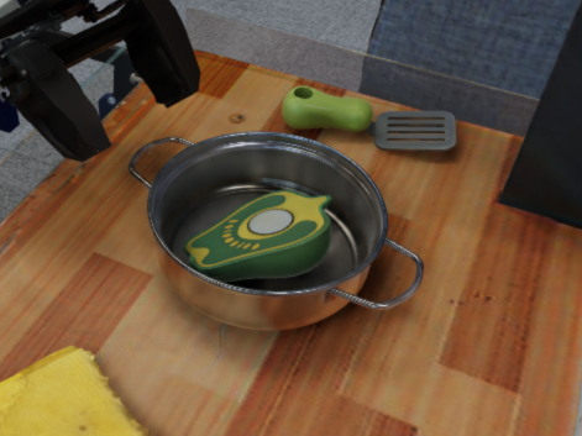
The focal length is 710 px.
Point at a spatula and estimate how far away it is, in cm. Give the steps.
Location: (347, 116)
Endpoints: (282, 107), (455, 138)
Apparent size = sqrt((455 - 282)^2 + (138 - 107)^2) = 176 px
True size ≈ 9.0 cm
Distance from the camera = focal length * true size / apparent size = 710 * 9.0 / 176 = 36.3 cm
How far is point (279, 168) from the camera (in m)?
0.340
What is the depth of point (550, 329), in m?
0.287
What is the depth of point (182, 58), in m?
0.327
